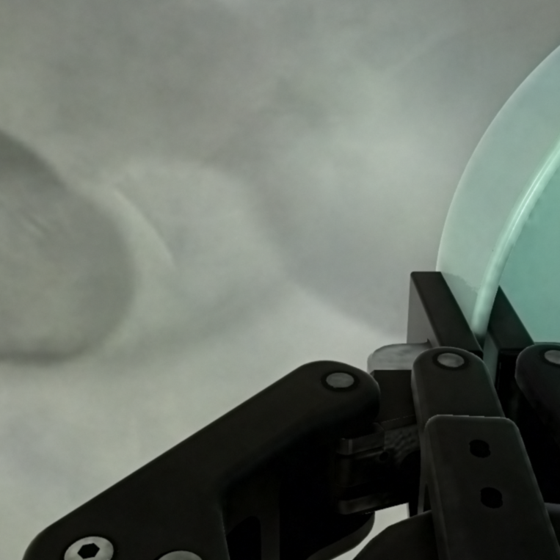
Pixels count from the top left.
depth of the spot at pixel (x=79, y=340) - 9.9 inches
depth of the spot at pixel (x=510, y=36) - 9.2 inches
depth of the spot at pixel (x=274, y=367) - 10.4 inches
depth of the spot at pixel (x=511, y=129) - 5.9 inches
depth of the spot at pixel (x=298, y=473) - 5.1 inches
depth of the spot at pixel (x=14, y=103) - 8.8 inches
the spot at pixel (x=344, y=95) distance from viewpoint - 9.2 inches
